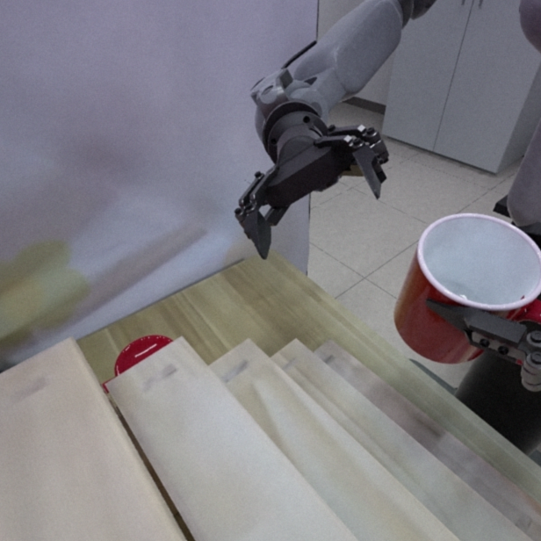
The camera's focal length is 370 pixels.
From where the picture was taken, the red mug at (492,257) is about 28.4 cm away.
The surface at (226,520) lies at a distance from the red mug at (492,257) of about 25.8 cm.
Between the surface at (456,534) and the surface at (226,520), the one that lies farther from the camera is the surface at (456,534).
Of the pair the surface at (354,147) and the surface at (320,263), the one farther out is the surface at (320,263).
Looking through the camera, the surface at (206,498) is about 22.2 cm away.
